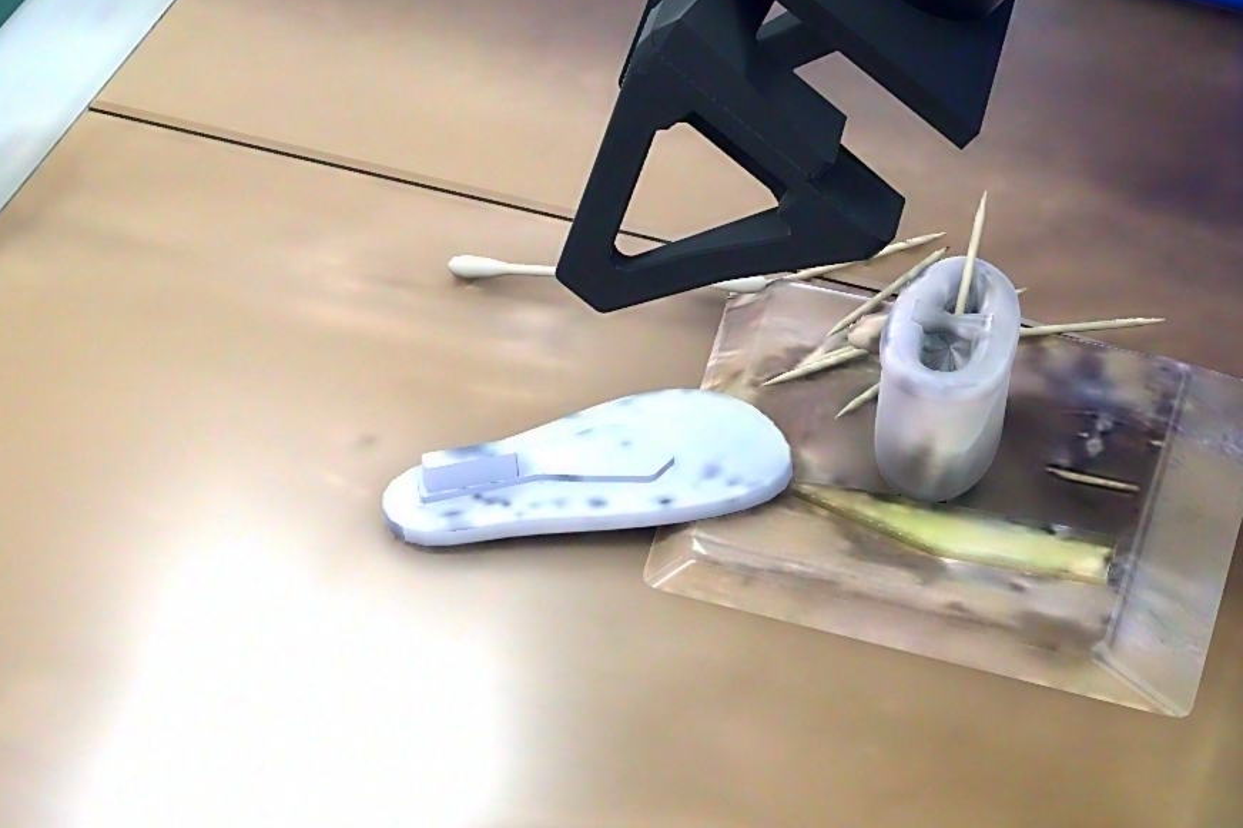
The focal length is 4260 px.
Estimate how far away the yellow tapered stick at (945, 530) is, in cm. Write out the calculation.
Real size ≈ 7.0 cm
Edges: (818, 507), (1113, 562)
Size in pixels = √((1113 - 818)² + (562 - 507)²) = 300 px
Depth = focal length · real size / size in pixels = 4260 · 7.0 / 300 = 99.4 cm
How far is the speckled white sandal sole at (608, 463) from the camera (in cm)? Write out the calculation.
Real size ≈ 9.6 cm
Edges: (384, 490), (786, 443)
Size in pixels = √((786 - 384)² + (490 - 443)²) = 405 px
Depth = focal length · real size / size in pixels = 4260 · 9.6 / 405 = 101.0 cm
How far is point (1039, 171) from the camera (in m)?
1.142
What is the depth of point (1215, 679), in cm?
97.4
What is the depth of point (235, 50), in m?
1.177
